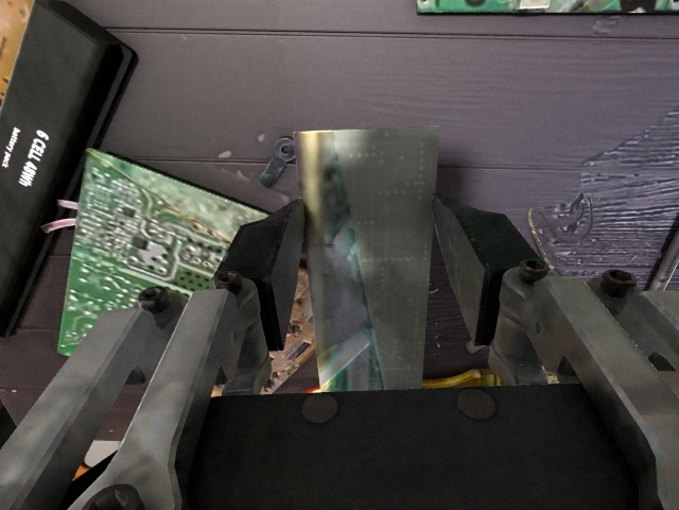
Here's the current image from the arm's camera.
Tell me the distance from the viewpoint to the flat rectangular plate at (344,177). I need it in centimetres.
13.1 centimetres from the camera.

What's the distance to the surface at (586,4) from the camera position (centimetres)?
17.4 centimetres.

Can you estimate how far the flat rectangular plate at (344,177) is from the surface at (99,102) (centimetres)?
roughly 14.6 centimetres

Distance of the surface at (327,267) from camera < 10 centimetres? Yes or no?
No.

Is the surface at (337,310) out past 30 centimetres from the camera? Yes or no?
No.

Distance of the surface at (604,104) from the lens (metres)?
That's 0.198 metres.

